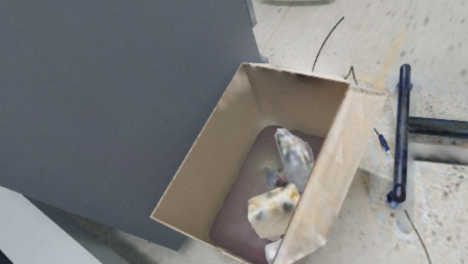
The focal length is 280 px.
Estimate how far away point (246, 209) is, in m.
0.786
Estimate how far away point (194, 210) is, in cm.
72.4
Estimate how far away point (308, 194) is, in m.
0.535
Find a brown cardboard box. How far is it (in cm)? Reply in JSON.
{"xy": [295, 106], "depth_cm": 77.8}
